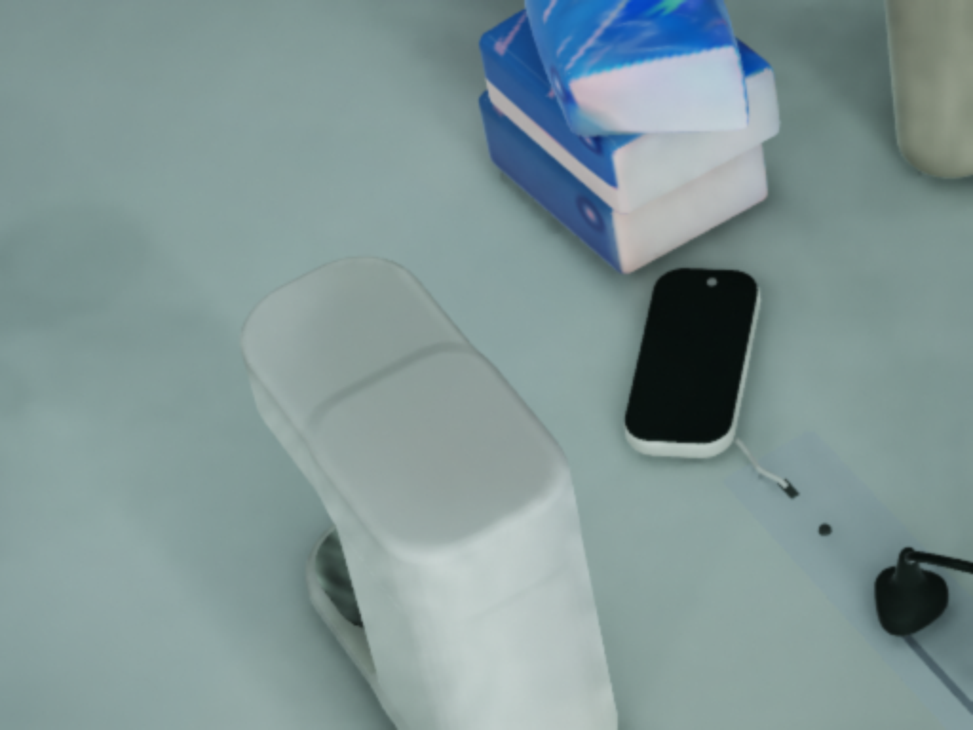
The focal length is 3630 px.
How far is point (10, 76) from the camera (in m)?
2.21
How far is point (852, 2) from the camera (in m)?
2.14
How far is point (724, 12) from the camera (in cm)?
192.5
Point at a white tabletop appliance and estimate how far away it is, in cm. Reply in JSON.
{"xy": [367, 407], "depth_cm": 170.1}
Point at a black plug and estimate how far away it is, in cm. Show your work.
Location: (922, 595)
Endpoints: (881, 572), (932, 623)
Apparent size = sqrt((932 - 881)**2 + (623 - 572)**2) = 72 px
Real size ~ 3.7 cm
Depth = focal length * real size / apparent size = 3630 * 3.7 / 72 = 186.5 cm
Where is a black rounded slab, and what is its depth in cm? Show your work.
Location: (700, 341)
Endpoints: (638, 351), (746, 373)
Apparent size = sqrt((746 - 638)**2 + (373 - 351)**2) = 110 px
Real size ~ 6.1 cm
Depth = focal length * real size / apparent size = 3630 * 6.1 / 110 = 201.3 cm
